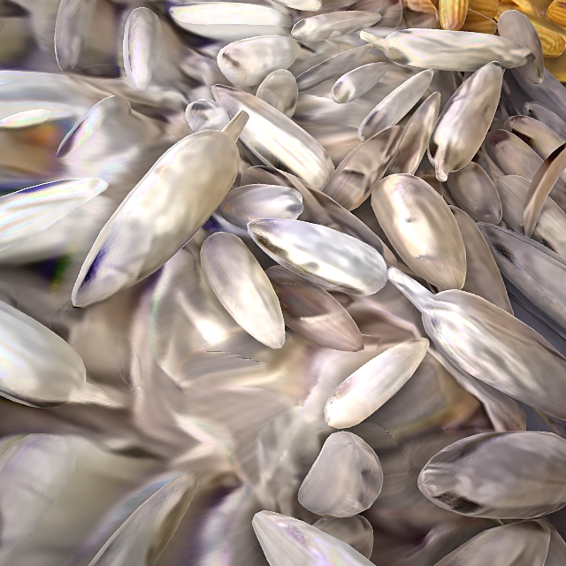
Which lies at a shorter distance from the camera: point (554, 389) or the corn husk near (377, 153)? point (554, 389)
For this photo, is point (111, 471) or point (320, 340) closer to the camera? point (111, 471)
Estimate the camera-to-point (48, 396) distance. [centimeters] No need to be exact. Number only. 49
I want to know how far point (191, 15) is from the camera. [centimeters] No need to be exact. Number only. 81
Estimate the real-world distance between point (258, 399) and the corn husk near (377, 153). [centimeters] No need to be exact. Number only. 33
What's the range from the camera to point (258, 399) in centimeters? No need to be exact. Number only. 52
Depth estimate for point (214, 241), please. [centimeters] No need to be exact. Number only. 59
